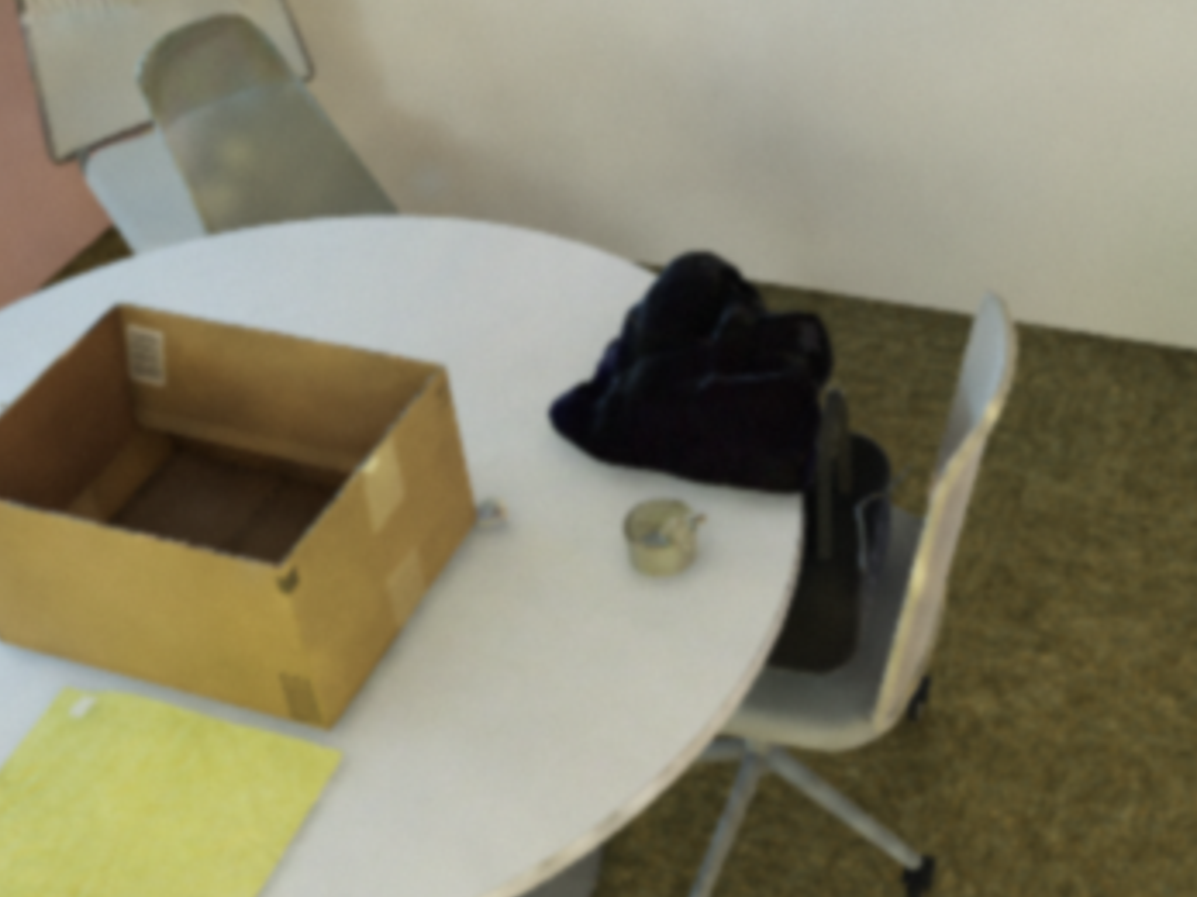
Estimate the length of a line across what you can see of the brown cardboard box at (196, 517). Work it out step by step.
Real span ~ 43.6 cm
Endpoints: (152, 682), (247, 328)
Span in pixels = sqrt((247 - 152)**2 + (682 - 328)**2) = 367 px
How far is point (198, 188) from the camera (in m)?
2.932
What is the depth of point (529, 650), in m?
2.157
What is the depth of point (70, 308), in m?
2.715
